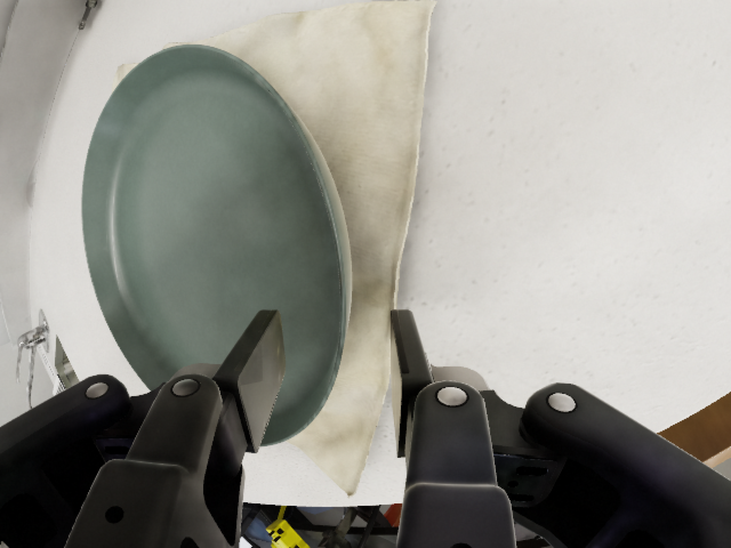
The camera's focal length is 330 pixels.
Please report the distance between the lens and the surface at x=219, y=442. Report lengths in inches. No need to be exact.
approx. 2 in
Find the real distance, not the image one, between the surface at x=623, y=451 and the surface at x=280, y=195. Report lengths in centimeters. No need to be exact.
approx. 16 cm
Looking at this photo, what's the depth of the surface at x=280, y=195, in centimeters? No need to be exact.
approx. 15 cm
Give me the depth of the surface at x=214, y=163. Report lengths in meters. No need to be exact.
approx. 0.17 m
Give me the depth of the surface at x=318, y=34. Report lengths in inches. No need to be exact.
approx. 5 in
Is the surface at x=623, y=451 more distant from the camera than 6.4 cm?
no
